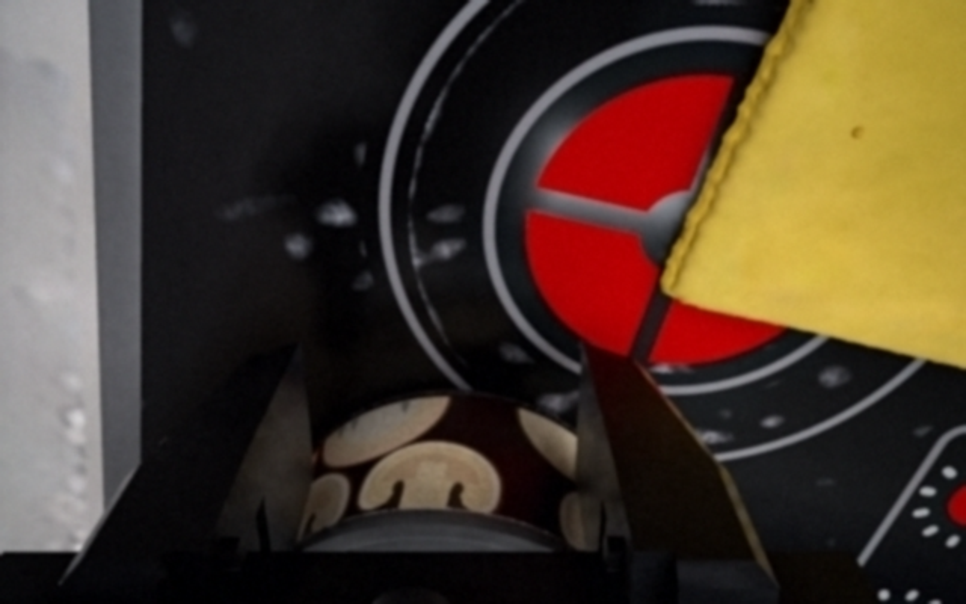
how far ahead along the gripper direction is point (239,331)
[centimeters] Leave out the unit. 1.4
How far to go forward till I'm level with point (17,20) (centimeters)? Leave out the unit. 1.0
Would point (735,334) remain out ahead of the end effector after it moves 2cm forward? Reply YES or NO. NO.
With respect to the gripper, is point (735,334) located on the left or on the right? right
